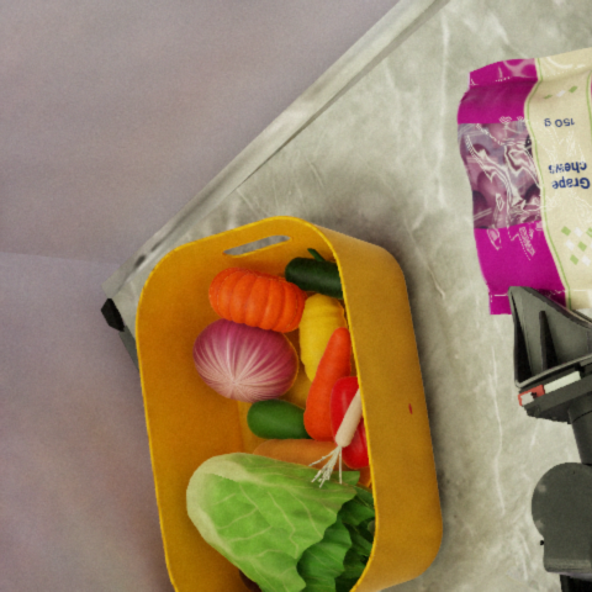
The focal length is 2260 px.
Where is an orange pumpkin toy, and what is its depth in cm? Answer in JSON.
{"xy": [264, 297], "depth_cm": 185.9}
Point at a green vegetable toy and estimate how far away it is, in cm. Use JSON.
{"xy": [284, 421], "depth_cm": 188.7}
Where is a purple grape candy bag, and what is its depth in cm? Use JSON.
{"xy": [586, 216], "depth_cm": 149.2}
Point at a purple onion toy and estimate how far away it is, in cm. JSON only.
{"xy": [247, 369], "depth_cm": 187.2}
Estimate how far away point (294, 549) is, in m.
1.762
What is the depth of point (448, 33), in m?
1.866
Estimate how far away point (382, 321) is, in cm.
181.0
